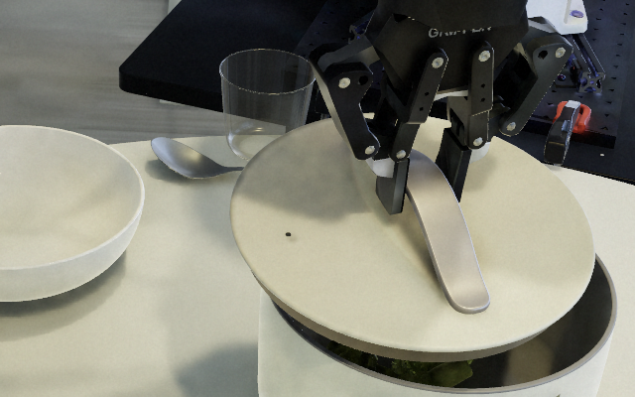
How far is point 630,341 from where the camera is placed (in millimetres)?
909

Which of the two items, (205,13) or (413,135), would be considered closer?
(413,135)

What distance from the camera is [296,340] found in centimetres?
69.8

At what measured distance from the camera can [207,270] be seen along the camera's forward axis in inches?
36.97

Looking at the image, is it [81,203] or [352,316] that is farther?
[81,203]

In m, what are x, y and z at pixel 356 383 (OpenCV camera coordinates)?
(0.020, 0.094, 0.678)

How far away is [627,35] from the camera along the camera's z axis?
1324mm

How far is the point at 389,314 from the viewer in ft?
2.187

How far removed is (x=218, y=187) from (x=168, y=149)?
53 mm

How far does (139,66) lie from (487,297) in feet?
2.016

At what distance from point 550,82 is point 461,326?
0.134m

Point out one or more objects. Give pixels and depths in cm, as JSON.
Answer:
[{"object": "silver spoon", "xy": [204, 168], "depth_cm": 104.8}]

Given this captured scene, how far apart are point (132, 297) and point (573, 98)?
0.489 m

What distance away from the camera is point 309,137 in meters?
0.779

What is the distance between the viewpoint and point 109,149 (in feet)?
3.146

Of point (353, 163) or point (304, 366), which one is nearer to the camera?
point (304, 366)

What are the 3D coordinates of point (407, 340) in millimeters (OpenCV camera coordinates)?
(44, 70, 654)

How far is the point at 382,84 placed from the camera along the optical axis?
0.682 meters
